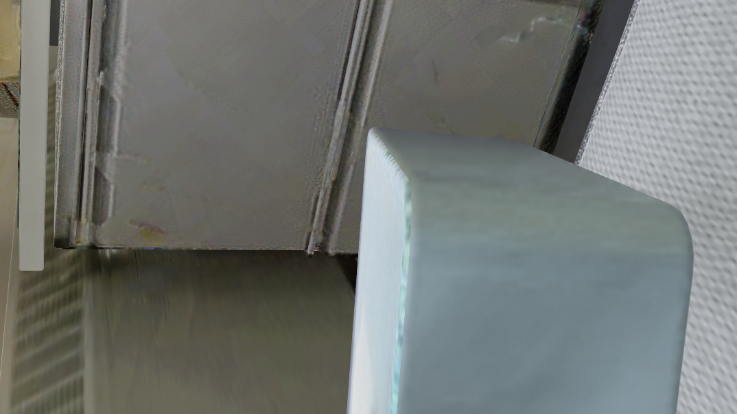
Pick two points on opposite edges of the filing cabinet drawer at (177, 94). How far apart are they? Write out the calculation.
Physical size ≈ 30.9 cm
Opposite edges: (78, 88), (337, 104)
Size in the image = √((337 − 78)² + (104 − 88)²) = 259 px
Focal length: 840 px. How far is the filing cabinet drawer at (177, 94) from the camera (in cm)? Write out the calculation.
Depth = focal length × physical size ÷ size in the image = 840 × 30.9 ÷ 259 = 100.2 cm
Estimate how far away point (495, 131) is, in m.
1.124
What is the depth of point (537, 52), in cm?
108.2
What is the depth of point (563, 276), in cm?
11.9
